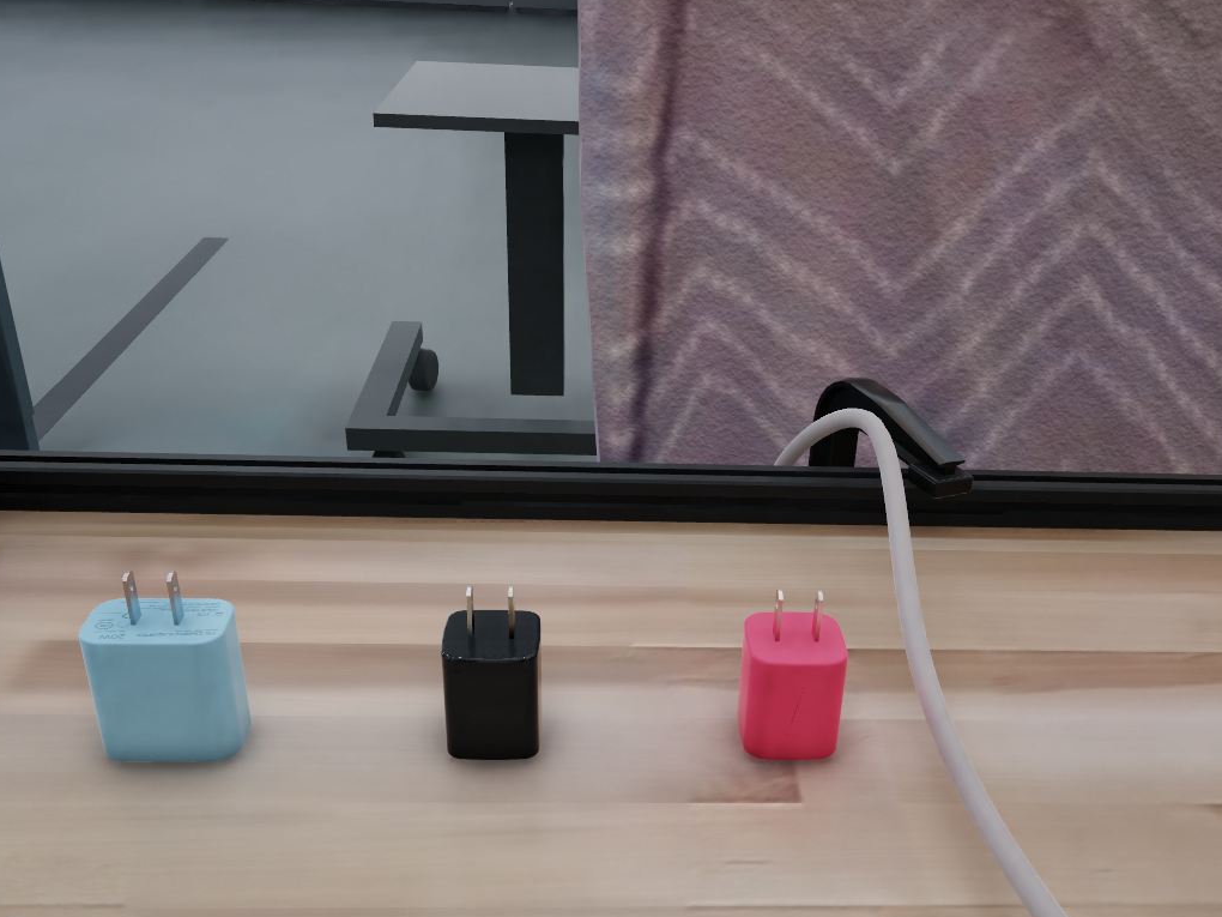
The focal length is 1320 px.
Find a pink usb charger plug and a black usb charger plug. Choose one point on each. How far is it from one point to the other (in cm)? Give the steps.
Pink usb charger plug: at (774, 705), depth ~ 41.7 cm
Black usb charger plug: at (498, 675), depth ~ 40.5 cm
Gap across the image ~ 8.6 cm
Depth gap = 41.7 - 40.5 = 1.2 cm
Straight-line distance = sqrt(gap across the image**2 + depth gap**2) = sqrt(8.6**2 + 1.2**2) = 8.7 cm
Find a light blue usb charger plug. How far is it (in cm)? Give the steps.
Position in the image: (183, 653)
Edges: (152, 598), (177, 760)
Size in pixels = sqrt((177 - 152)**2 + (760 - 598)**2) = 164 px
Physical size ~ 5.1 cm
Distance = focal length * physical size / size in pixels = 1320 * 5.1 / 164 = 41.0 cm
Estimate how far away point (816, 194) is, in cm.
103.0
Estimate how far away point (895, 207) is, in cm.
104.0
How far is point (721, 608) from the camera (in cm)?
51.4
